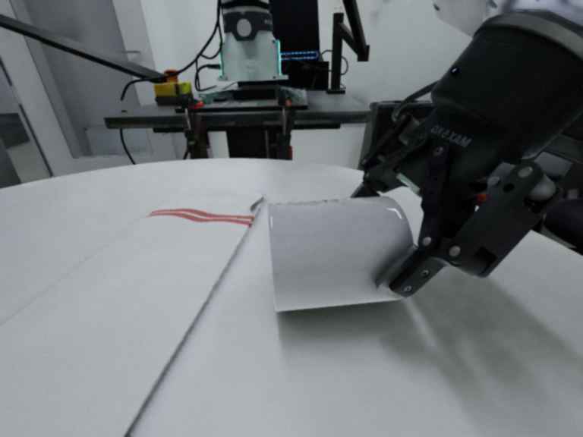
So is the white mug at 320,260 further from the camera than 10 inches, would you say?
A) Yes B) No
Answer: B
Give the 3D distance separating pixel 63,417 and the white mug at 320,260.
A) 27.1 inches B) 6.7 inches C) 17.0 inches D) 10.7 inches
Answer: B
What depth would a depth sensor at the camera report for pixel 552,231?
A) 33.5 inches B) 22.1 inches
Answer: A
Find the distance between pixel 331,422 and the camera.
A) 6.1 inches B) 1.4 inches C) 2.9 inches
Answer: A
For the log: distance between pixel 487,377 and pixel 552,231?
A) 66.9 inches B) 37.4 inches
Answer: B
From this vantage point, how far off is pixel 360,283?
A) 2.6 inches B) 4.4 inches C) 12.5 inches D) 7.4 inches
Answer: D
